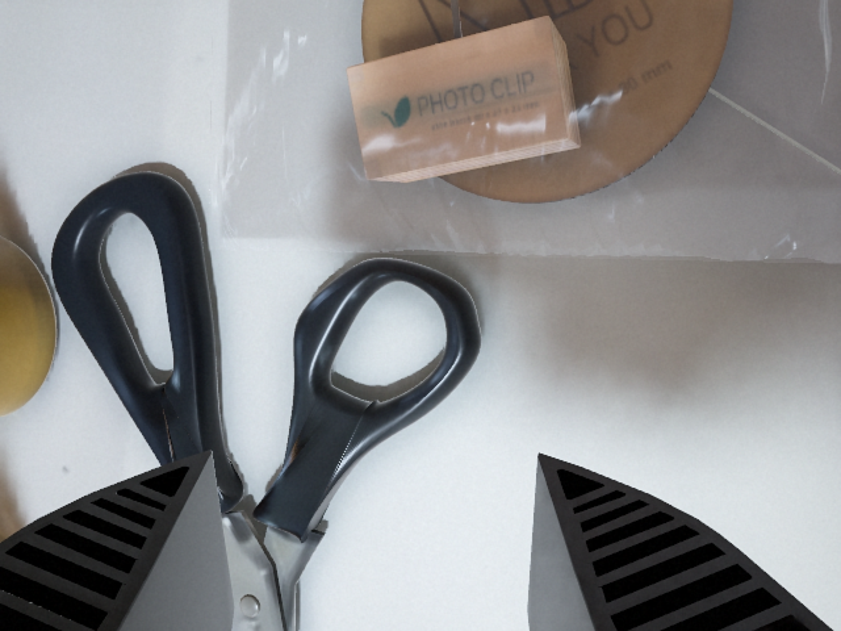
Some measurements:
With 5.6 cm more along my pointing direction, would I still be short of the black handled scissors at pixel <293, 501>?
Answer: yes
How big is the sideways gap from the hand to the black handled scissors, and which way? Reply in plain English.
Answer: 2.6 cm left or so.
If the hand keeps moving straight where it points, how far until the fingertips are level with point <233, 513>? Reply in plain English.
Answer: Approximately 8.8 cm.
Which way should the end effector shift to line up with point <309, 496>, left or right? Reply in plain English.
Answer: That's left.
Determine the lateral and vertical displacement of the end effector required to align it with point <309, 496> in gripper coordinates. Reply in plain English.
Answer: It's 2.2 cm left and 5.4 cm down in the gripper's frame.
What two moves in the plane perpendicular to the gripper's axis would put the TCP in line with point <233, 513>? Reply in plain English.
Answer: Move 4.3 cm left and 6.5 cm down.
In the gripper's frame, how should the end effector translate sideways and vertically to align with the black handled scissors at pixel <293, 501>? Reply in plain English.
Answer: Go 2.6 cm left and 5.7 cm down.
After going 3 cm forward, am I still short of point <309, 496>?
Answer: yes
